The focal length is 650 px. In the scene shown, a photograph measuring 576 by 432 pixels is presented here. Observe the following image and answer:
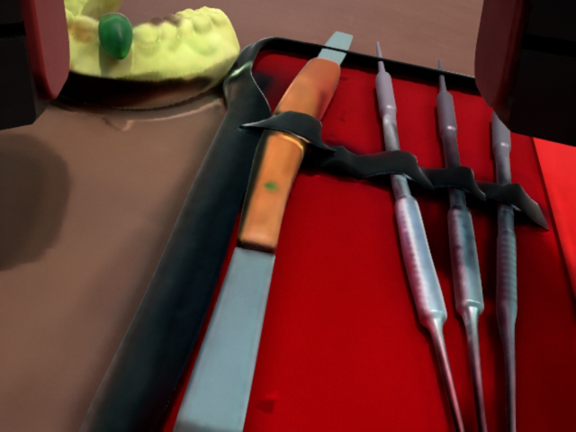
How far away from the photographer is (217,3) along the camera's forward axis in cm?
28.5

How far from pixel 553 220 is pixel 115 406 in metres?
0.132

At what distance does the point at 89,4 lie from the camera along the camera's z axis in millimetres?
227

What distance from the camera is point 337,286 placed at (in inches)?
6.16

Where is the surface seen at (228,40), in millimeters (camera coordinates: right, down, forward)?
(-20, -58, 216)

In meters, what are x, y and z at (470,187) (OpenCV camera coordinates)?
(0.051, -0.008, 0.184)

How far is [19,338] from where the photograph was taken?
13.7cm

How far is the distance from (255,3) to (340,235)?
0.519ft

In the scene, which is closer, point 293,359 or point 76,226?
point 293,359

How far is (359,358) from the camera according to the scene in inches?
5.54

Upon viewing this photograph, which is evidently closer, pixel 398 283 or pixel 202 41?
pixel 398 283

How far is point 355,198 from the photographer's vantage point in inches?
7.24

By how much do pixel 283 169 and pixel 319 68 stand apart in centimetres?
6.0

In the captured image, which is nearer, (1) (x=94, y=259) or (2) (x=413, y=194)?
(1) (x=94, y=259)

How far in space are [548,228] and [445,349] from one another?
0.212 feet

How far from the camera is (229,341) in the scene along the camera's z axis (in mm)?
132

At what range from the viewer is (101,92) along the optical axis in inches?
7.92
